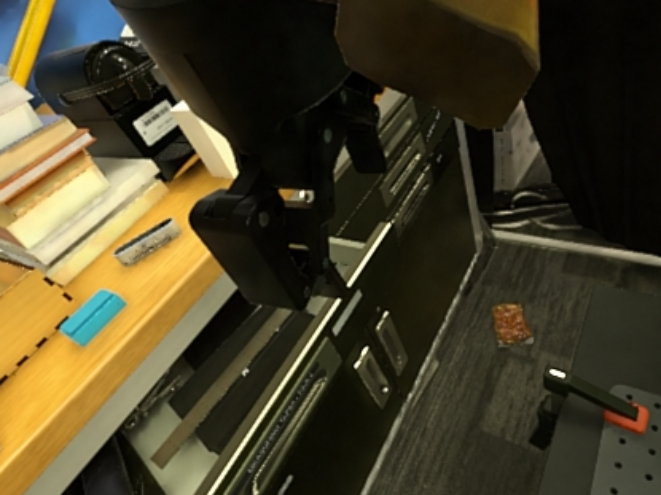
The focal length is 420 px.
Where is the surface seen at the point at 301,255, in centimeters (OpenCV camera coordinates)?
(-1.1, 0.3, 19.4)

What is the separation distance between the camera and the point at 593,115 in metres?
1.18

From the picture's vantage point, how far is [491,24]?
7.2cm

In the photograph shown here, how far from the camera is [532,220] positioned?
1615 mm

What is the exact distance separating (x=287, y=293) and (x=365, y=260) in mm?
391

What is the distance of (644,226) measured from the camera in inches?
50.10

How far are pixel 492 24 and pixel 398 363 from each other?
103.8 cm

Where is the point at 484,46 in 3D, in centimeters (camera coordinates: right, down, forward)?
(2.9, -3.6, 7.3)

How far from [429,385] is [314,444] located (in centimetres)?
63.0

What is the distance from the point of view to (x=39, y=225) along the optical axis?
2.017 ft

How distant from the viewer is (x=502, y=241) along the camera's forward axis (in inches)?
64.77

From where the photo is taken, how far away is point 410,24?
7.6 centimetres

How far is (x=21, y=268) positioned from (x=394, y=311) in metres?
0.70

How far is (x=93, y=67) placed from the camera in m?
0.65

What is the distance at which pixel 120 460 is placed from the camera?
1.752 feet

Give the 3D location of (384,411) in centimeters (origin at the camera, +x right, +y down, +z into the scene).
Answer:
(14.4, 40.0, 104.0)

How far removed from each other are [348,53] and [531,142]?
2.02 meters
